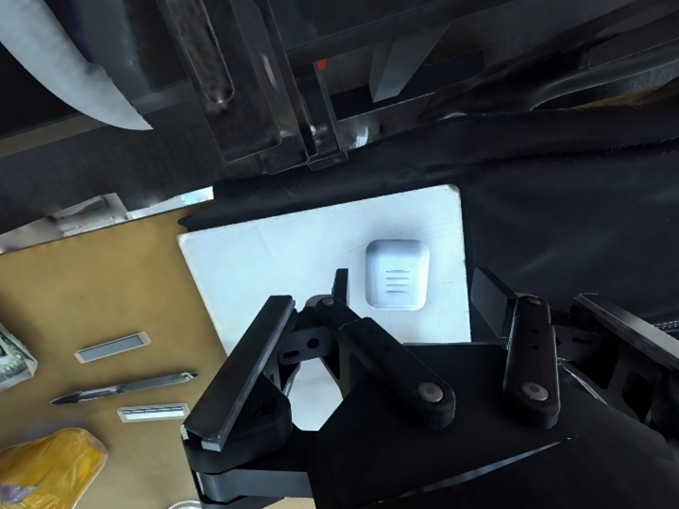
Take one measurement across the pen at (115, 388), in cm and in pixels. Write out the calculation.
Physical size: about 14.3 cm
Endpoints: (49, 402), (195, 373)
Size in the image = sqrt((195 - 49)^2 + (402 - 373)^2) = 149 px
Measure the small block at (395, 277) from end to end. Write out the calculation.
Physical size: about 4.9 cm
Endpoints: (395, 309), (397, 238)
Size in the image = sqrt((397 - 395)^2 + (309 - 238)^2) = 71 px
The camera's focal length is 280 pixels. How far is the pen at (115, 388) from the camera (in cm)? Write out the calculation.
Depth = focal length * physical size / size in the image = 280 * 14.3 / 149 = 26.9 cm
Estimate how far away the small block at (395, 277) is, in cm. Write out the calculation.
Depth = focal length * physical size / size in the image = 280 * 4.9 / 71 = 19.3 cm
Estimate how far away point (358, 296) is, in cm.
21.5
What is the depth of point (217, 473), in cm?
6.3
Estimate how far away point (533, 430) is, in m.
0.065
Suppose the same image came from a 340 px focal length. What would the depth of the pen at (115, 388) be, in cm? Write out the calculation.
Depth = focal length * physical size / size in the image = 340 * 14.3 / 149 = 32.6 cm
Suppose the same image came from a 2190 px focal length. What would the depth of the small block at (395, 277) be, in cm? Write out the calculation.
Depth = focal length * physical size / size in the image = 2190 * 4.9 / 71 = 151.1 cm
